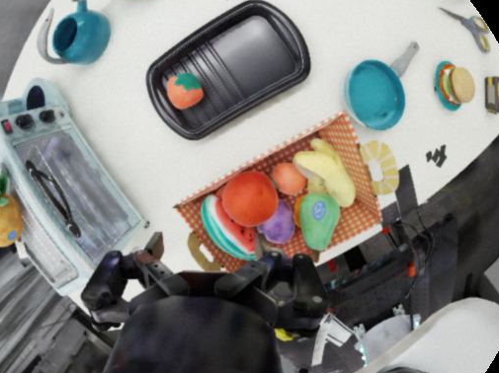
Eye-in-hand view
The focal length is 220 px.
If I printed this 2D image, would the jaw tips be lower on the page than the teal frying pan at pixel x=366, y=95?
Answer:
yes
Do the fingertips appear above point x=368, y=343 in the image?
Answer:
yes
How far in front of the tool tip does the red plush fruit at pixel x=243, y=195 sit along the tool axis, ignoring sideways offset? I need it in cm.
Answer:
6.6 centimetres
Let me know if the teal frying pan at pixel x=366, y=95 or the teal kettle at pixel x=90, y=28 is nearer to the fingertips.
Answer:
the teal frying pan
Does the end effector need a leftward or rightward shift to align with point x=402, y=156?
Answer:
right
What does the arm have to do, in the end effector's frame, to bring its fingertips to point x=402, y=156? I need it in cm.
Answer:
35.0 centimetres right, 8.5 centimetres up and 11.9 centimetres forward
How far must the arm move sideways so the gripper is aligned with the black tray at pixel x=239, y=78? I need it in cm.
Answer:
4.1 centimetres right
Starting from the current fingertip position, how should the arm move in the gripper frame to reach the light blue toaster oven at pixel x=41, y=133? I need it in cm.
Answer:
30.3 centimetres left, 12.4 centimetres up and 11.3 centimetres forward
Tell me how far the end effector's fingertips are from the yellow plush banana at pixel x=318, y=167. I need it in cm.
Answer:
17.7 centimetres
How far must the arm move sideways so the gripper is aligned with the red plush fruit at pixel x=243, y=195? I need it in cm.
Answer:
3.9 centimetres right
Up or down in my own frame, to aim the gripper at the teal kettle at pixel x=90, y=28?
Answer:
up
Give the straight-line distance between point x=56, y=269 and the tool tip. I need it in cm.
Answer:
31.8 centimetres
